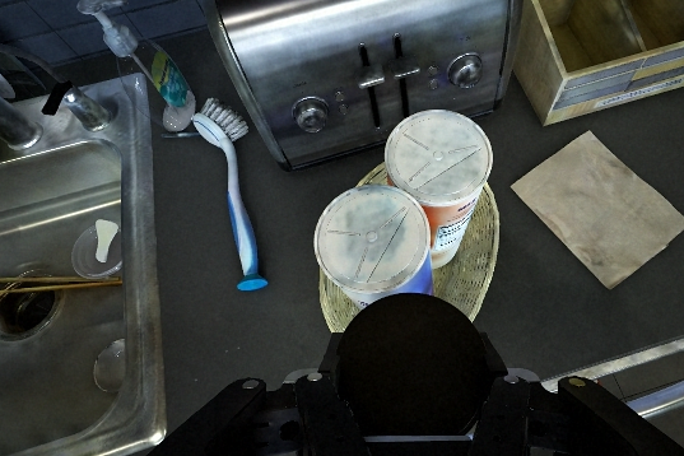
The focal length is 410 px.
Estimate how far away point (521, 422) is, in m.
0.105
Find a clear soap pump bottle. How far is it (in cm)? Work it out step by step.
Position in the image: (175, 101)
Edge pixels: (132, 52), (184, 129)
Size in the image = √((184 − 132)² + (129 − 52)²) = 93 px
True size ≈ 11.1 cm
Distance = focal length × true size / size in the image = 410 × 11.1 / 93 = 48.9 cm
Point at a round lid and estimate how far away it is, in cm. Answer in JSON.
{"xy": [83, 249], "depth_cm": 62.6}
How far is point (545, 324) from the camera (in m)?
0.426
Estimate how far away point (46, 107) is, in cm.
48.7
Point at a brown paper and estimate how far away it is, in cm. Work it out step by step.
Position in the image: (609, 198)
Edge pixels: (552, 155), (651, 258)
Size in the image = √((651 − 552)² + (258 − 155)²) = 143 px
True size ≈ 15.7 cm
Distance = focal length × true size / size in the image = 410 × 15.7 / 143 = 45.0 cm
